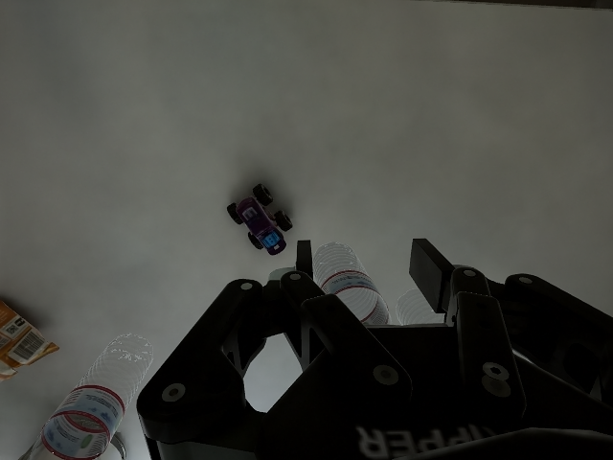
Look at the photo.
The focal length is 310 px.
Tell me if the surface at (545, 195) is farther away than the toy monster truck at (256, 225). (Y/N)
Y
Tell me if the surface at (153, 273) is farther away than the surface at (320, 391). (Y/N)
Y
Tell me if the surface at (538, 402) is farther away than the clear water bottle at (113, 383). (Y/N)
N
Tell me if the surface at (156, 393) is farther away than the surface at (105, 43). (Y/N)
N
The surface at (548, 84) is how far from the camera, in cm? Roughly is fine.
38 cm
